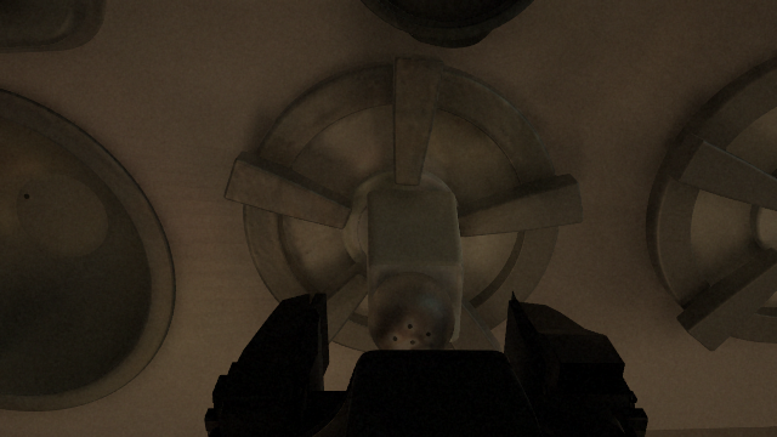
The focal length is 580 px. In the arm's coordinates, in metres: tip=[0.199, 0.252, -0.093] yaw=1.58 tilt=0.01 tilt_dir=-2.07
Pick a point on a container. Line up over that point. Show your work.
Container: pixel (418, 240)
Going straight down, the gripper lands at: (414, 309)
Gap right in the picture ≈ 0.001 m
Gap up in the picture ≈ 0.016 m
Picture right, in the arm's axes = (cos(yaw), sin(yaw)) = (cos(1.58), sin(1.58)) = (-0.009, 1.000)
Picture up, in the arm's axes = (-sin(yaw), cos(yaw)) = (-1.000, -0.009)
Move = gap right × picture right + gap up × picture up = 0.001 × (-0.009, 1.000) + 0.016 × (-1.000, -0.009) = (-0.016, 0.001) m
New position = tip + move = (0.199, 0.252) + (-0.016, 0.001) = (0.183, 0.253) m
Length of the move = √((-0.016)² + 0.001²) = 0.016 m
Lined up to begin with (within 0.02 m)? 0.016 < 0.02, so yes
